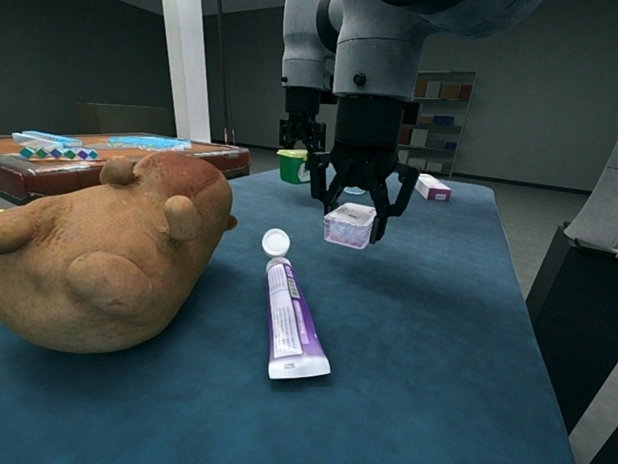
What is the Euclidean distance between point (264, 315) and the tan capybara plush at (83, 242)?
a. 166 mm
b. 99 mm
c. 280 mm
a. 166 mm
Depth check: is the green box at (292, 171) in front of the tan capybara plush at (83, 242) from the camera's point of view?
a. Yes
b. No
b. No
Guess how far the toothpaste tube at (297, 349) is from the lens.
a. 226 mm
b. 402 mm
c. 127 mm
a. 226 mm
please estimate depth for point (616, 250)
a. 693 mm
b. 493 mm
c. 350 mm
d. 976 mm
b. 493 mm
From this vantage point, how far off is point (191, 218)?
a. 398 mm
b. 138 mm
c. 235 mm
c. 235 mm
